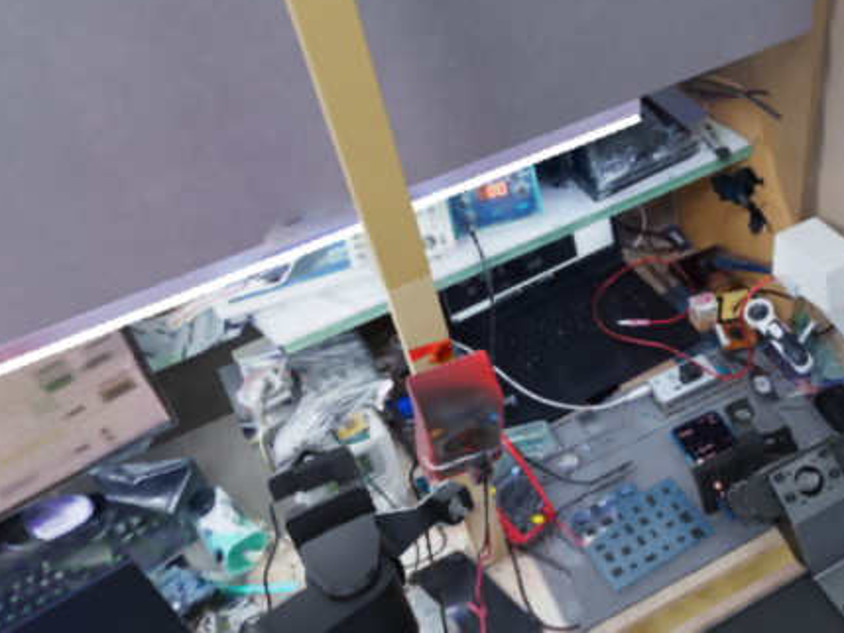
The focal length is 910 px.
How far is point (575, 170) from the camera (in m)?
1.260
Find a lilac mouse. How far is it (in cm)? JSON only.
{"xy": [56, 512], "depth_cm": 126.9}
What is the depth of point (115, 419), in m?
1.204
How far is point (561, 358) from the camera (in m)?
1.427
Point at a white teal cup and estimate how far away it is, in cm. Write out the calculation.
Position in the image: (244, 541)
Edges: (192, 497), (252, 561)
Span in the image = √((252 − 192)² + (561 − 497)²) = 88 px
Real span ≈ 12.3 cm
Depth = focal length × real span ÷ span in the image = 910 × 12.3 ÷ 88 = 127.2 cm
